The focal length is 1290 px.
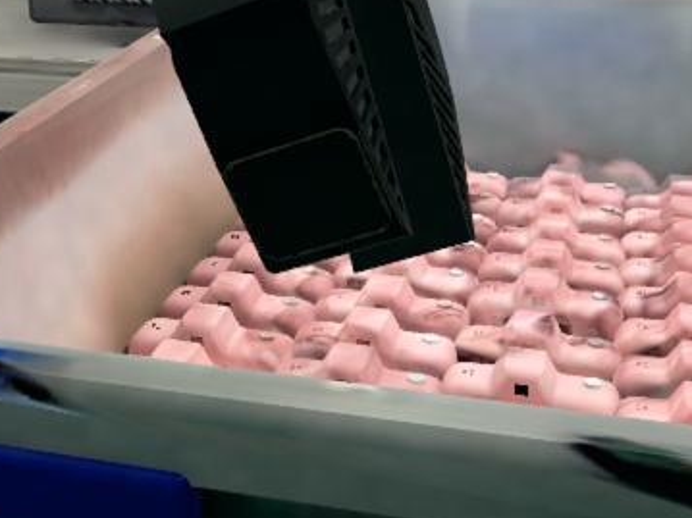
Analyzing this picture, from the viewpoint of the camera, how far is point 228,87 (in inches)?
8.53

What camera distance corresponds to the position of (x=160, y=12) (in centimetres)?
21.3

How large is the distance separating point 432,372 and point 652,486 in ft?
1.036

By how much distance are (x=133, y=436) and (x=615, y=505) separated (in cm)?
12.4

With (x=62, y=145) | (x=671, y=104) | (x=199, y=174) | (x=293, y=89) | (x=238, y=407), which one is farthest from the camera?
(x=671, y=104)

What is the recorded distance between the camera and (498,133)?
0.920m

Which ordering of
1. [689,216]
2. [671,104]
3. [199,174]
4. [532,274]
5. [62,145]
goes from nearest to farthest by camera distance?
[62,145] → [532,274] → [199,174] → [689,216] → [671,104]

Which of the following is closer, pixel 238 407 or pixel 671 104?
pixel 238 407

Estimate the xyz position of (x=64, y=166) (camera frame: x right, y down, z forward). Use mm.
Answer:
(-128, -42, 581)

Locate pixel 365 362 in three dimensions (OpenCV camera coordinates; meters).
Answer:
(0.009, 0.047, 0.589)

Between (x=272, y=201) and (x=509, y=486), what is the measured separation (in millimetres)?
128

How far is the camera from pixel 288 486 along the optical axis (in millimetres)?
335

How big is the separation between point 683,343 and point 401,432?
33.0 cm

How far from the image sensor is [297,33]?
0.211 meters

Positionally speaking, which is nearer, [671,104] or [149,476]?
[149,476]

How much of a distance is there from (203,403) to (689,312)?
1.254ft

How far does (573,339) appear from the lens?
25.45 inches

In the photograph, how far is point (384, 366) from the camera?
631 millimetres

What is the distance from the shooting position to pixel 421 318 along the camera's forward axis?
0.669m

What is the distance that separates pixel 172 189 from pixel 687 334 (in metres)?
0.283

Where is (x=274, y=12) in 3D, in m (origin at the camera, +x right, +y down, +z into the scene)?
(-0.012, -0.040, 0.210)

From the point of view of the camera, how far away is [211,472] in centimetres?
33.9

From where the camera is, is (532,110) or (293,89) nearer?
(293,89)
